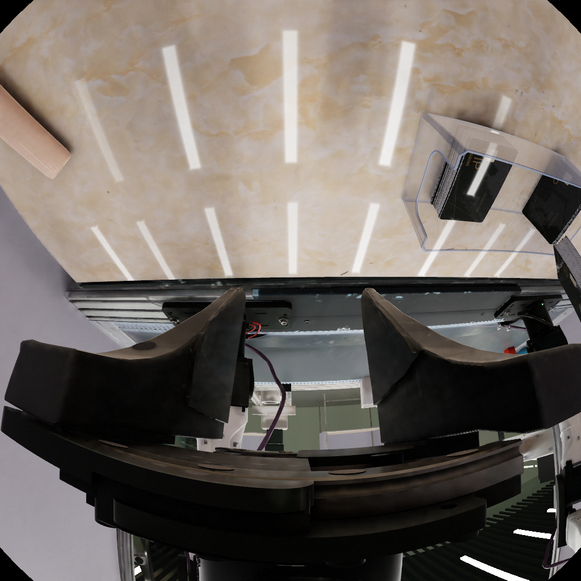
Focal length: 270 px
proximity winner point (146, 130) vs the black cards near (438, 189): point (146, 130)
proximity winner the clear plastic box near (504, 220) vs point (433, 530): point (433, 530)
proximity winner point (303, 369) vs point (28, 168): point (28, 168)
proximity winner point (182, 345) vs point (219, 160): point (182, 345)
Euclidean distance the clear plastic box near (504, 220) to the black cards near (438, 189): 96 millimeters
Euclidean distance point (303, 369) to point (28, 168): 674 millimeters
